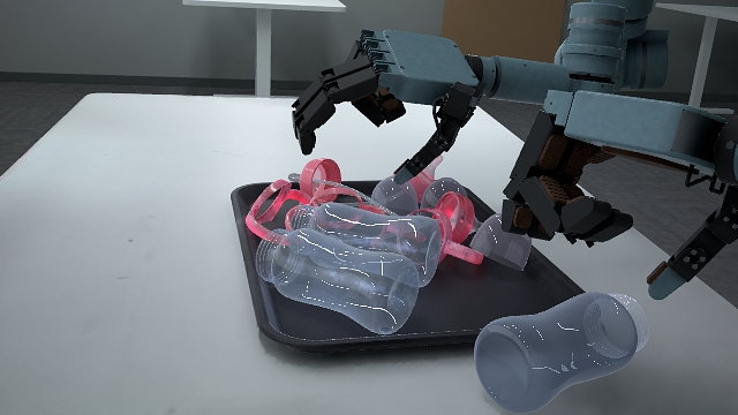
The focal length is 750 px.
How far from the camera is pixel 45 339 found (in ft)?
1.994

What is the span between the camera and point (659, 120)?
42.6 cm

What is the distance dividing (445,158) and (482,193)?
17.1 cm

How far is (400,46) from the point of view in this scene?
0.812 meters

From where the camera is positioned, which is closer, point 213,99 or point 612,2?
point 612,2

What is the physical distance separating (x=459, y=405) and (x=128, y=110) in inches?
40.28

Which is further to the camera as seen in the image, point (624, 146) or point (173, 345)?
point (173, 345)

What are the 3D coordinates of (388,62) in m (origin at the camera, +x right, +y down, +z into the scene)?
(0.020, -0.150, 0.780)

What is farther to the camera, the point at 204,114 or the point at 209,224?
the point at 204,114

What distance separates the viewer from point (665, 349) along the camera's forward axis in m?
0.651

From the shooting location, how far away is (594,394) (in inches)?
22.75

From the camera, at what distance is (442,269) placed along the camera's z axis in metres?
0.777

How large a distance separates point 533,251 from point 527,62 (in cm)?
21.5

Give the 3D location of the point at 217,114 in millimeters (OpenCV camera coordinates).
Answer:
(-280, -171, 1387)

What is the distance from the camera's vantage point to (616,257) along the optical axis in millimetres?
843

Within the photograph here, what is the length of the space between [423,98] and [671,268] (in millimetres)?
339

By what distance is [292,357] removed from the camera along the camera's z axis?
60.3 centimetres

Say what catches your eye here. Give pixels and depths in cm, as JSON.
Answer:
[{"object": "clear plastic baby bottle", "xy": [543, 363], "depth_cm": 51.5}, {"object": "pink bottle handle", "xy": [334, 191], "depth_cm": 82.1}]
